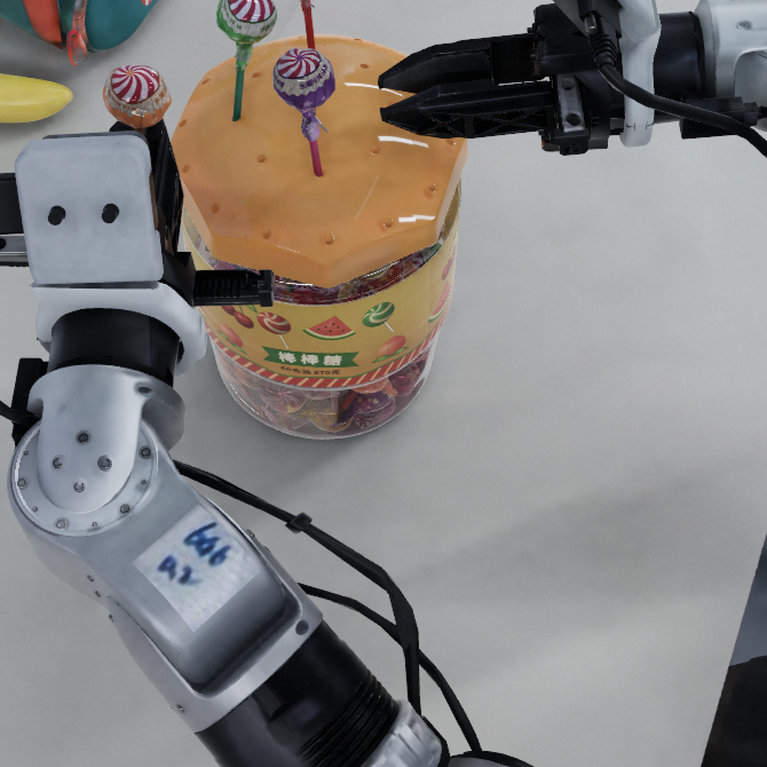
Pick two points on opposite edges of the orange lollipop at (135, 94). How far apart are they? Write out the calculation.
Actual span ≈ 2.8 cm
Opposite edges: (106, 77), (165, 112)
Span in the image = √((165 − 106)² + (112 − 77)²) = 69 px
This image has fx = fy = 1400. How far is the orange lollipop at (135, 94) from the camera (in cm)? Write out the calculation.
Depth = focal length × actual span ÷ span in the image = 1400 × 2.8 ÷ 69 = 56.8 cm
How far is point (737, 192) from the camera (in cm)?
91.5
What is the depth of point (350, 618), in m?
0.775
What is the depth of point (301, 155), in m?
0.672
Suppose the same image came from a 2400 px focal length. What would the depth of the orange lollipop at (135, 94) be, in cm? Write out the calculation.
Depth = focal length × actual span ÷ span in the image = 2400 × 2.8 ÷ 69 = 97.4 cm
